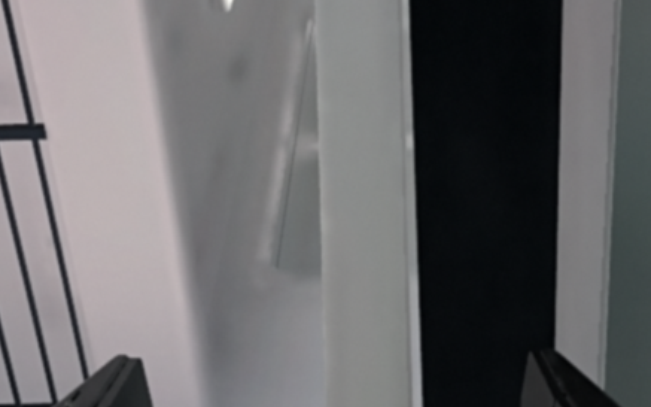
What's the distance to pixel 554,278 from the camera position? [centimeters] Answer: 20.8
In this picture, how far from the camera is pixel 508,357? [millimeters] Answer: 216
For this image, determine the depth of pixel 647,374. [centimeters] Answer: 46.7
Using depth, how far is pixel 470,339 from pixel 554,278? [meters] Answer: 0.018
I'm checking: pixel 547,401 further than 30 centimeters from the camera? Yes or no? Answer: no
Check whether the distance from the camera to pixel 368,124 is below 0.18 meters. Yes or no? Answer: yes
